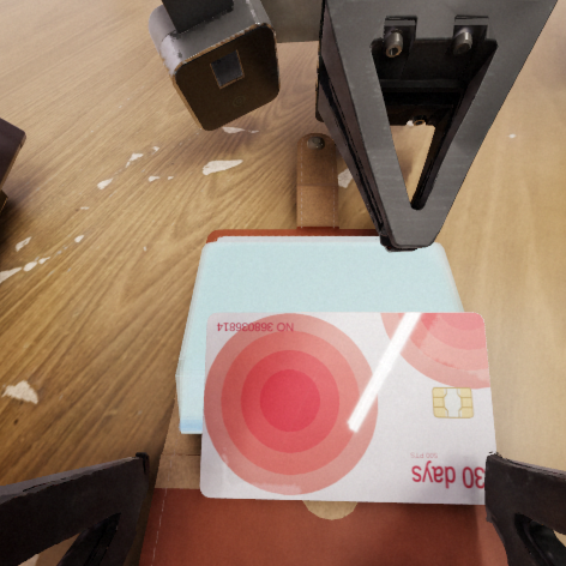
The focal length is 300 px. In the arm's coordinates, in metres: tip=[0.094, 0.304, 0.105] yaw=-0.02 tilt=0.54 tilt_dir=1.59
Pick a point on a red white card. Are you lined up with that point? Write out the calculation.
Red white card: pixel (405, 414)
Going straight down, the gripper lands at: (311, 481)
Gap right in the image ≈ 0.028 m
Gap up in the image ≈ 0.017 m
Image right, in the arm's axes = (cos(yaw), sin(yaw)) = (cos(-0.02), sin(-0.02)) = (1.000, -0.020)
Image up, in the arm's axes = (-sin(yaw), cos(yaw)) = (0.020, 1.000)
Move = gap right × image right + gap up × image up = 0.028 × (1.000, -0.020) + 0.017 × (0.020, 1.000) = (0.028, 0.016) m
Goal = tip + move = (0.094, 0.304) + (0.028, 0.016) = (0.122, 0.320) m
Distance to move = √(0.028² + 0.016²) = 0.032 m
Lined up (within 0.02 m)? 0.032 ≥ 0.02, so no
